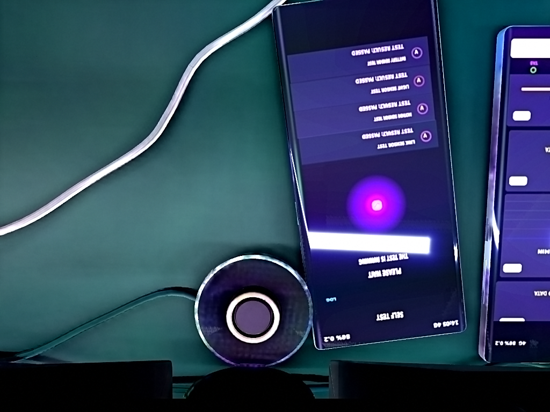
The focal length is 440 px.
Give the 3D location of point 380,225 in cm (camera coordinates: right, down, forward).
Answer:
(4.9, 0.9, 20.3)

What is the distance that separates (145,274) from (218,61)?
0.359 ft

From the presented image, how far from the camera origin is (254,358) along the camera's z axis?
0.205 meters

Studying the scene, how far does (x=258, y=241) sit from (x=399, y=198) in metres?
0.070

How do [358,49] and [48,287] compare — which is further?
[48,287]

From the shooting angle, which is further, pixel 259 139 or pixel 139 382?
pixel 259 139

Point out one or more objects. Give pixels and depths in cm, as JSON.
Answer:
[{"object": "white charging cable", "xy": [70, 192], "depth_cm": 20.8}, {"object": "dark round disc", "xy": [265, 336], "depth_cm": 19.7}, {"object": "smartphone", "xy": [362, 295], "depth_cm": 20.7}]

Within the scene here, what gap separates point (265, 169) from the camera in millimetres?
210

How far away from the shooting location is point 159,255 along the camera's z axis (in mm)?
216

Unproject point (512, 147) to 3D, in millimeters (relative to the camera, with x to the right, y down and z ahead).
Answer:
(109, -27, 199)

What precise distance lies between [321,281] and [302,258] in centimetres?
1.6

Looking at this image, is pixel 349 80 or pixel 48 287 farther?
pixel 48 287

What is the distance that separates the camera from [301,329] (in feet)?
0.666

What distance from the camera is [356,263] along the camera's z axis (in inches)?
8.07

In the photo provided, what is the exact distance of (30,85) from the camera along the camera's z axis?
206 millimetres

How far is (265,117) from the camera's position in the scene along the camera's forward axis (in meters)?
0.208

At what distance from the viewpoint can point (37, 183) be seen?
0.211 metres
